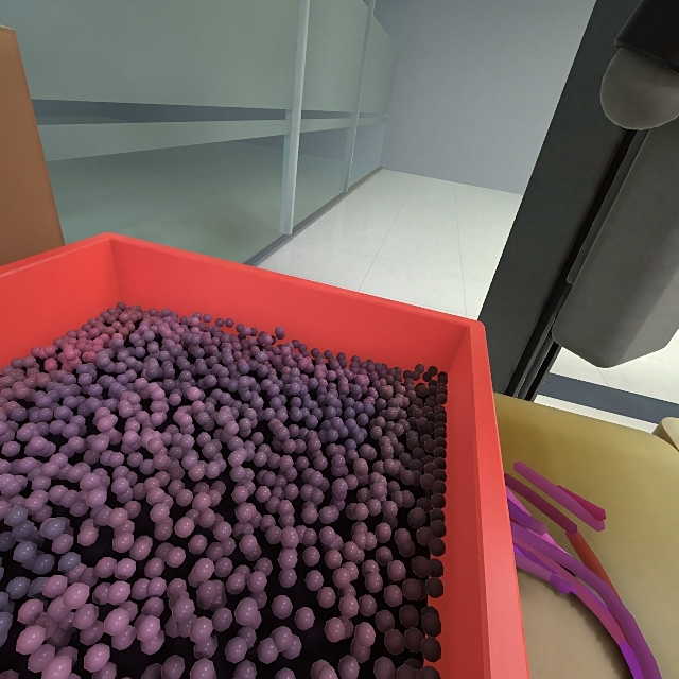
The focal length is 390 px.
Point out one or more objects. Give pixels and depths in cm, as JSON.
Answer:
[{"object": "purple strands", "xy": [535, 552], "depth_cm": 16.0}]

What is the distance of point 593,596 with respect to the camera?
0.149 metres

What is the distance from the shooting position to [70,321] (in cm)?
22.1

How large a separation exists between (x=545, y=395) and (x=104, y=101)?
176.4 cm

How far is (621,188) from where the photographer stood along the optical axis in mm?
448

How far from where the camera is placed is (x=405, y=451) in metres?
0.183

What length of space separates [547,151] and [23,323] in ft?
2.015

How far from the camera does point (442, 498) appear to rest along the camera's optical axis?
139mm

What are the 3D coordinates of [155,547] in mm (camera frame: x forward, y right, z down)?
(131, -62, 70)

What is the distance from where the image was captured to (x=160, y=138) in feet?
4.220

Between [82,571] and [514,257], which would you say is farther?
[514,257]

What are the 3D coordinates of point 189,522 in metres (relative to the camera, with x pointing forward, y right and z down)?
(0.118, -0.046, 0.056)

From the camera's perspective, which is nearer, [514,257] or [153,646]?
[153,646]

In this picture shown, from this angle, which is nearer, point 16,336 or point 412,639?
point 412,639

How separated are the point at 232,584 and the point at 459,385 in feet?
0.392

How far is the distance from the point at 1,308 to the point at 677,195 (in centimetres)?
56.3

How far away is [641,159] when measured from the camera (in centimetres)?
42.1

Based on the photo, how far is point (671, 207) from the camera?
0.404m
